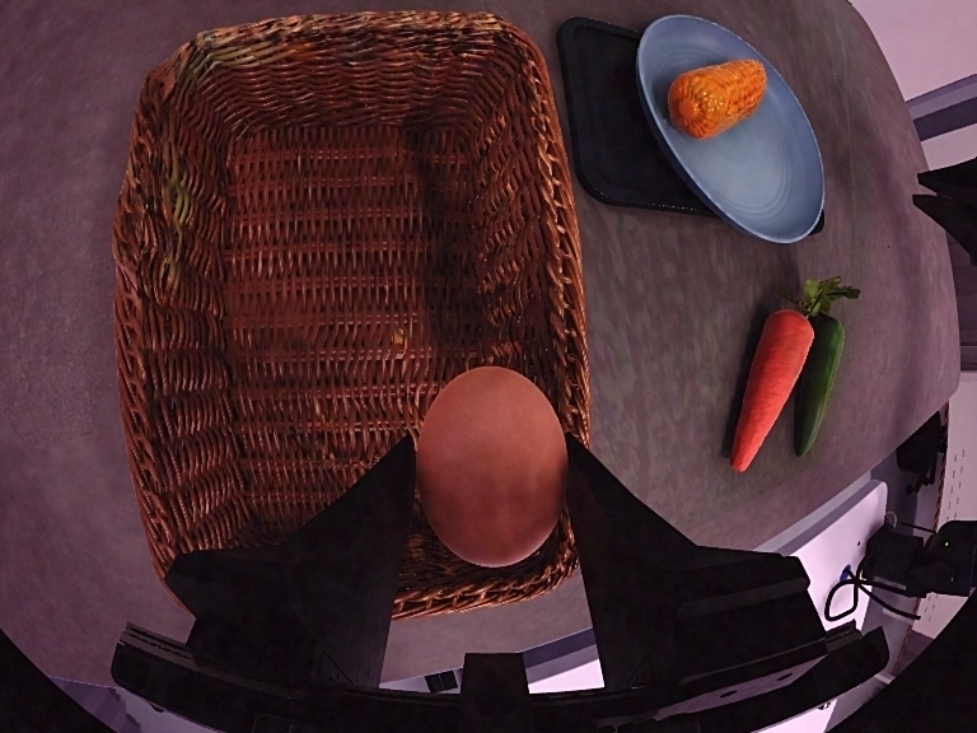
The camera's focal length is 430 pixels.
1. You're looking through the wrist camera. How would you move to aim straight at the corn cob at pixel [699, 103]? (in inches) Reply in plain English.
Move the gripper 5 inches right and 5 inches up.
2. Camera view: the green vegetable at pixel [828, 359] left or right of the gripper? Reply in plain English.
Going by the photo, right.
3. Where's the brown wicker basket at pixel [373, 270] relative to the claw, left or right? Reply in plain English.
For the brown wicker basket at pixel [373, 270], it's left.
4. Along the direction of approach, how far does the carrot at pixel [762, 404] lie ahead of the tips? (in inches) Reply in plain English.
4 inches or so.
5. how far up or down should you move the gripper, in its own frame, to line up on the brown wicker basket at pixel [373, 270]? (in inches) Reply in plain English.
The brown wicker basket at pixel [373, 270] is 1 inch up.
